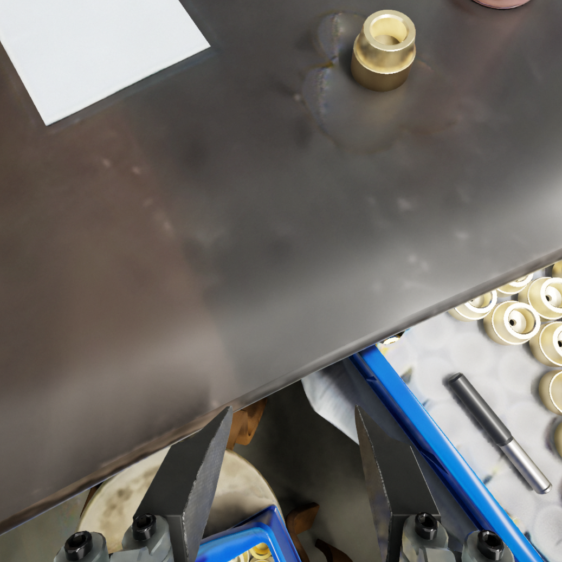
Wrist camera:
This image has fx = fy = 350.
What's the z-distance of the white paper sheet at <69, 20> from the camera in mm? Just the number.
269
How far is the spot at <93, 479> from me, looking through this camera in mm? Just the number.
179
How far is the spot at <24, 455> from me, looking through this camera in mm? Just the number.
184
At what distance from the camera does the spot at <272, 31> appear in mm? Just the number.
257
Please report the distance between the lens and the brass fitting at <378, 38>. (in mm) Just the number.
232
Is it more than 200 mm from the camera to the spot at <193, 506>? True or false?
False
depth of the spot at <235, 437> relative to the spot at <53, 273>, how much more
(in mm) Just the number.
304
